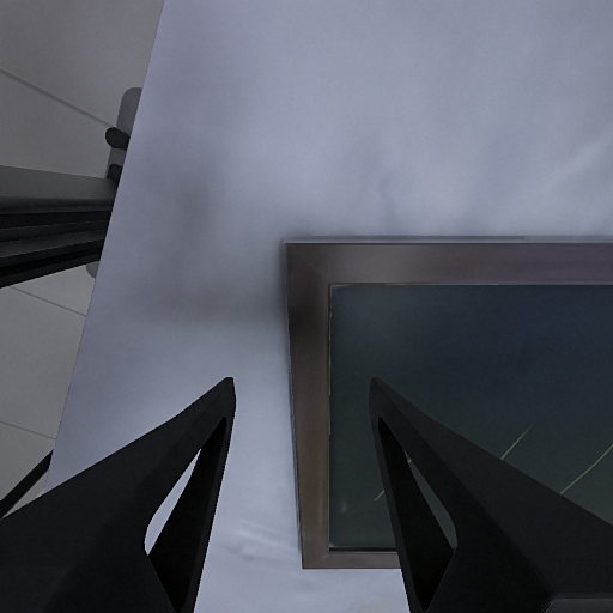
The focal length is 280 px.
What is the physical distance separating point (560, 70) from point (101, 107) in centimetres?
101.5

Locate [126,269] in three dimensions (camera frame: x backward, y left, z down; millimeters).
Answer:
(-173, 110, -22)

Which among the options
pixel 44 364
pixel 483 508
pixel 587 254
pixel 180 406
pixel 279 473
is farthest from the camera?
pixel 44 364

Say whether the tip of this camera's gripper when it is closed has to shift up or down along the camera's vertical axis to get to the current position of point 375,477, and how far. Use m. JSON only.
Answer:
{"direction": "down", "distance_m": 0.100}

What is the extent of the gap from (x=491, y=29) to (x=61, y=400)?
4.869 ft

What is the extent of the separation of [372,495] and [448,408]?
3.79 inches

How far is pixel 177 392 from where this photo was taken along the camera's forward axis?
0.660 feet

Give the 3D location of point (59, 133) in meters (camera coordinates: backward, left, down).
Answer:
(-0.783, 0.685, -0.479)

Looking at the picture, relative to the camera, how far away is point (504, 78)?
0.140m

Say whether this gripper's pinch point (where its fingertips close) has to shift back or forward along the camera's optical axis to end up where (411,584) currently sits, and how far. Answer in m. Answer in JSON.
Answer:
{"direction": "back", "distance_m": 0.039}

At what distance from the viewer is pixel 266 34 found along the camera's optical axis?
0.135 metres

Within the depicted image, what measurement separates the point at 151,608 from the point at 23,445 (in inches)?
65.32

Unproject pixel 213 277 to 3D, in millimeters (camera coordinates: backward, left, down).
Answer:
(-174, 57, -18)

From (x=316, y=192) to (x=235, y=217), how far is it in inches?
1.91

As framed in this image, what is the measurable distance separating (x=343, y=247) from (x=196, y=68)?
0.114m

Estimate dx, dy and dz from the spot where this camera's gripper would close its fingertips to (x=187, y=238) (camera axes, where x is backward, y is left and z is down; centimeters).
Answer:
(-5.2, 6.9, -7.3)

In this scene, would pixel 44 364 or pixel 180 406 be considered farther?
pixel 44 364

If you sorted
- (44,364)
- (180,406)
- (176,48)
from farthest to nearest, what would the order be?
(44,364) > (180,406) > (176,48)

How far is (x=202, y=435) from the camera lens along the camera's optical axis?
0.262 ft

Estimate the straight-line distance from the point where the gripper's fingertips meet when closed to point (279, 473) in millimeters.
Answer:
152

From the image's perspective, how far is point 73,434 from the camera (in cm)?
21.4

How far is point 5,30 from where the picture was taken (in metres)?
0.706

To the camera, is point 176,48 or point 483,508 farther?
point 176,48

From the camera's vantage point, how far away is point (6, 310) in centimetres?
95.8

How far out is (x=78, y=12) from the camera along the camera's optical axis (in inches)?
27.39

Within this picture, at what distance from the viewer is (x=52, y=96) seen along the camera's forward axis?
75.4 cm
